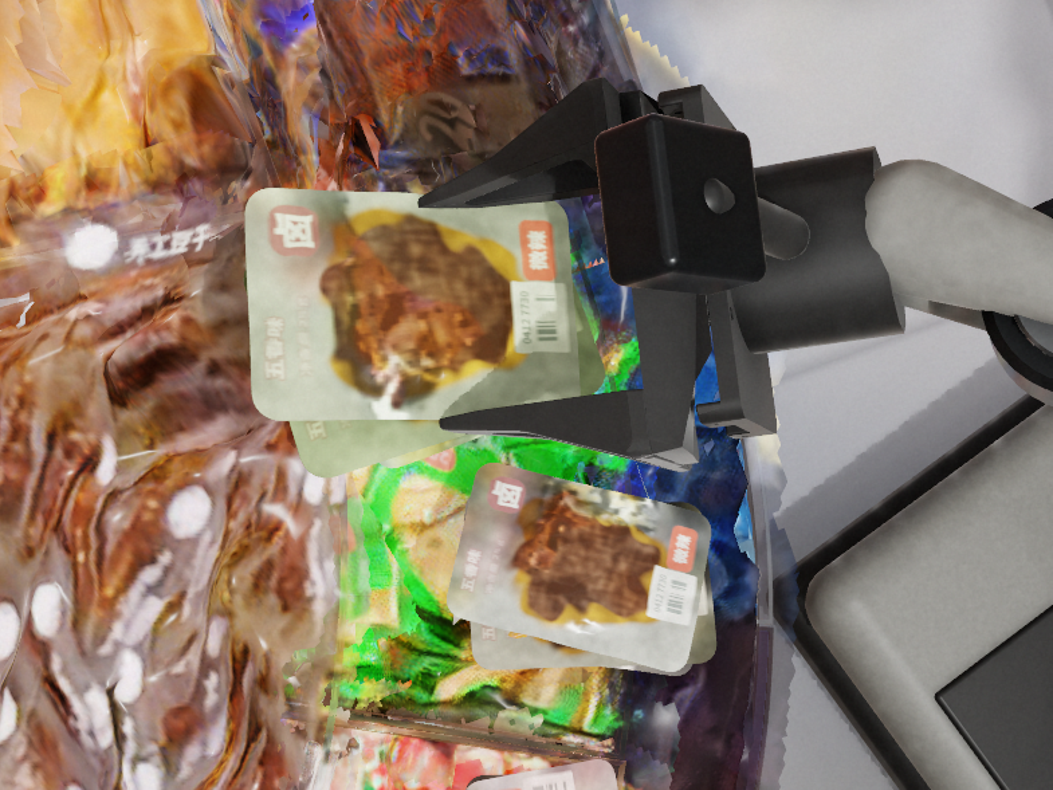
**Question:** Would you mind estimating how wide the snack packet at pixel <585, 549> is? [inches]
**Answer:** 3.0 inches

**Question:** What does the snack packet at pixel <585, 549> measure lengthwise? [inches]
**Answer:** 4.4 inches

